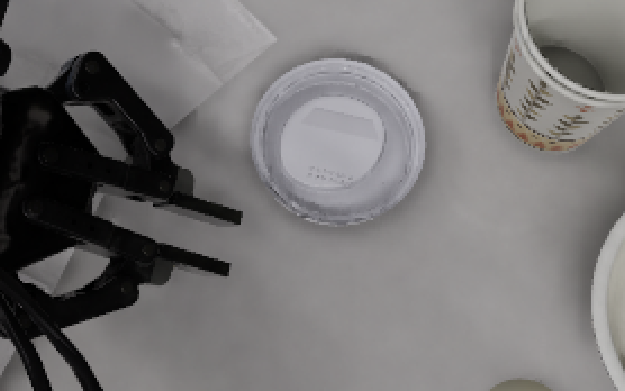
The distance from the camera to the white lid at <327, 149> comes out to sixty-five centimetres.
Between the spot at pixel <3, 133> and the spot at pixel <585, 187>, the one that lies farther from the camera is the spot at pixel <585, 187>.
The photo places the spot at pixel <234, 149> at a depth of sixty-six centimetres.
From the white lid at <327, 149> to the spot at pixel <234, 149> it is five centimetres.
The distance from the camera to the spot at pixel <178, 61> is sixty-seven centimetres.
